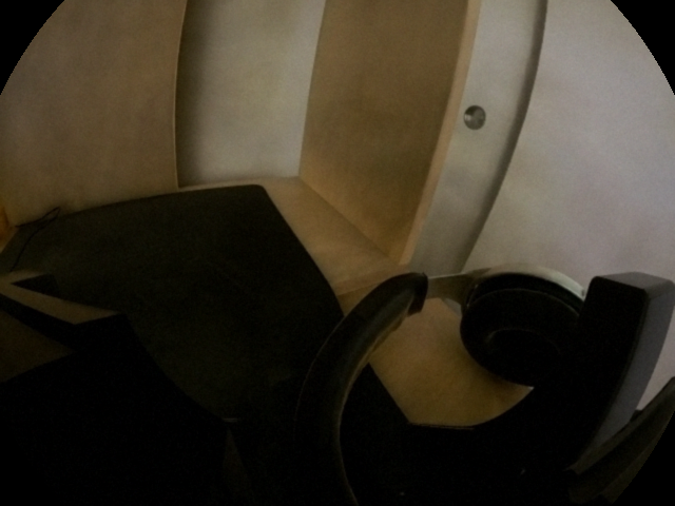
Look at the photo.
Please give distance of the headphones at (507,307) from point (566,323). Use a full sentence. Measured point to point, the headphones at (507,307) and point (566,323) are 3.8 centimeters apart.
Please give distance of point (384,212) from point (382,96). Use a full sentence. Measured point to point, point (384,212) and point (382,96) are 11.7 centimeters apart.
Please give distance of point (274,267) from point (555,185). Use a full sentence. Measured point to point, point (274,267) and point (555,185) are 49.0 centimeters apart.
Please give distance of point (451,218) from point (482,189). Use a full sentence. Measured point to point, point (451,218) and point (482,189) are 12.1 centimeters apart.
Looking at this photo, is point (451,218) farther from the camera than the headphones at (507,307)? Yes.
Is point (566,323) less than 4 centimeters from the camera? No.
